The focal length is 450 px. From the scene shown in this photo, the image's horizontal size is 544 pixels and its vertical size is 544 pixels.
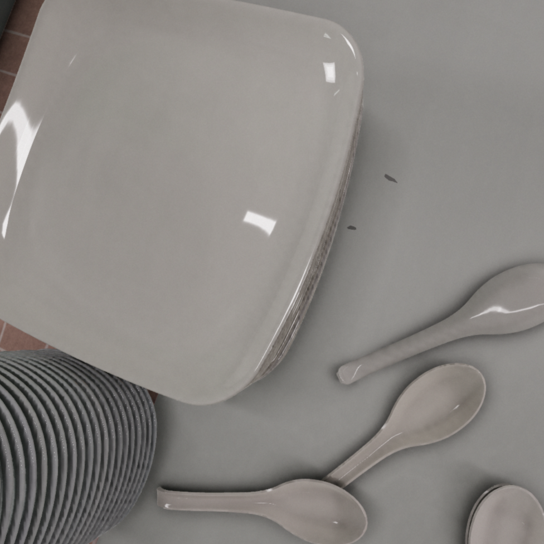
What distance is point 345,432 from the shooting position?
32.1cm

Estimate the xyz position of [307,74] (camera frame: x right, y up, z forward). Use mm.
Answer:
(22, 118, 270)

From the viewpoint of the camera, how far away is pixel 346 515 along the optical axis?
29.0 cm

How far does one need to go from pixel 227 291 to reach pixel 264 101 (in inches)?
4.70

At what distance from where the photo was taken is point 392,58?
34.2 centimetres

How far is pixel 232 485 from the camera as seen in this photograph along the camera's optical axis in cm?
33.8

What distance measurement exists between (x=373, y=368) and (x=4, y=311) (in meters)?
0.247

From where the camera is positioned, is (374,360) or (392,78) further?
(392,78)

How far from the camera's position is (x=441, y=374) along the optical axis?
0.976 ft

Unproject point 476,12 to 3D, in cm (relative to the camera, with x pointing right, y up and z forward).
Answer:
(15.0, 19.0, 33.0)

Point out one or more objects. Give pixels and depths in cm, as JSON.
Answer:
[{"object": "spoon", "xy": [423, 417], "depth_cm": 30.6}]

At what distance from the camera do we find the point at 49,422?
0.236 metres

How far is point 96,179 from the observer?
0.303m

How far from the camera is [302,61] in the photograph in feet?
0.889

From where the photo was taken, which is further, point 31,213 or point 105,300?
point 31,213

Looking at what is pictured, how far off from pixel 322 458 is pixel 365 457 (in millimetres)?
32

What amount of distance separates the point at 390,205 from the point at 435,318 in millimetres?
87

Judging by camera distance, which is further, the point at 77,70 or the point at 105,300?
the point at 77,70
